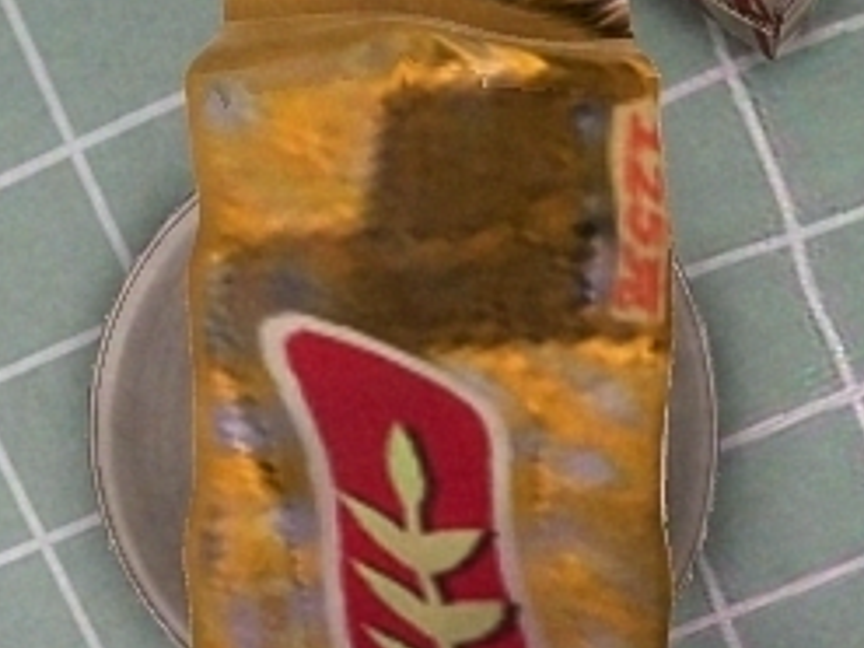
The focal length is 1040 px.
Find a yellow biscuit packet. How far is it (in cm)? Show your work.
Position in the image: (445, 176)
Opposite edges: (192, 444), (664, 444)
Apparent span = 664 − 192 = 472 px
Actual span ≈ 5.5 cm
Distance = focal length × actual span ÷ apparent span = 1040 × 5.5 ÷ 472 = 12.1 cm
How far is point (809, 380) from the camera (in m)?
0.242
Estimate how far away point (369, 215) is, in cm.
11.7
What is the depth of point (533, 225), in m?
0.118
